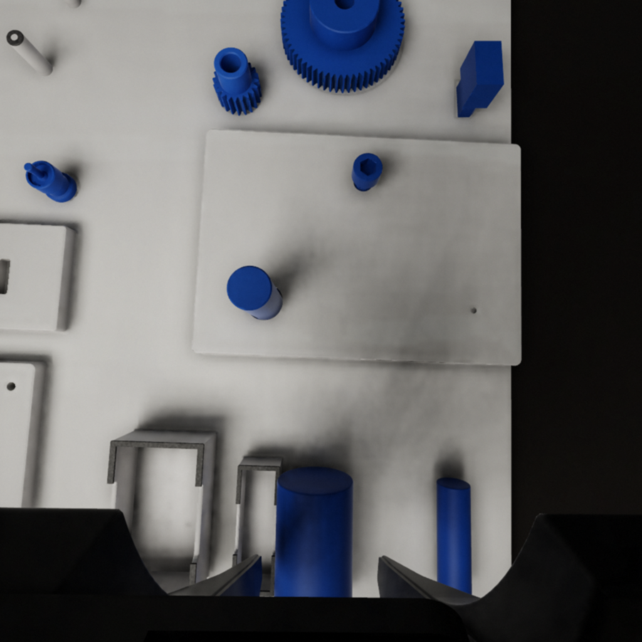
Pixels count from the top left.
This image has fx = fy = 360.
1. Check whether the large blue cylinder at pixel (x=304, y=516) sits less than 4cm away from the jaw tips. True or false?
True.
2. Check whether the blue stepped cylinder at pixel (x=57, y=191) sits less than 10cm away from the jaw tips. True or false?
False.
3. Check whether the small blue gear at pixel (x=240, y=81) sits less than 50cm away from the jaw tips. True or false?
True.
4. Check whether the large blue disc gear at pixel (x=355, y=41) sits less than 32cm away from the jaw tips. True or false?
True.
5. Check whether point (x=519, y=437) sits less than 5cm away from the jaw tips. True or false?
False.
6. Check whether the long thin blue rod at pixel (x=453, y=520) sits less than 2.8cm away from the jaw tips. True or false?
False.
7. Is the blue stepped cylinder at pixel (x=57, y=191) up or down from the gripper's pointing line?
up
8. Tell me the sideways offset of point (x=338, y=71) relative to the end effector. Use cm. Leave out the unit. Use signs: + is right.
0.9
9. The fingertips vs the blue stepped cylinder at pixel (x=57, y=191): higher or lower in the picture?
Lower.
